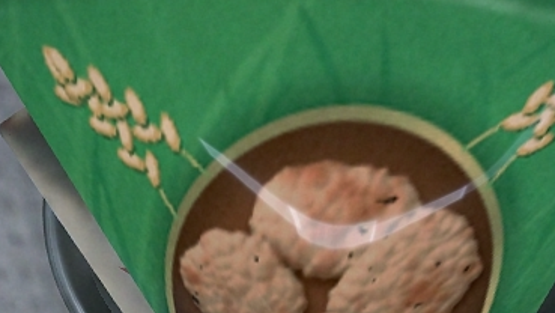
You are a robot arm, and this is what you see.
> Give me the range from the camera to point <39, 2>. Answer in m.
0.09 m
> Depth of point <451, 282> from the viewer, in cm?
10 cm
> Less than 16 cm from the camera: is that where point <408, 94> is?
Yes
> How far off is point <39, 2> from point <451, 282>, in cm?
7 cm
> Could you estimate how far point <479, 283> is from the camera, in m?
0.10 m
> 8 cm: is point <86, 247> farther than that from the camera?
Yes
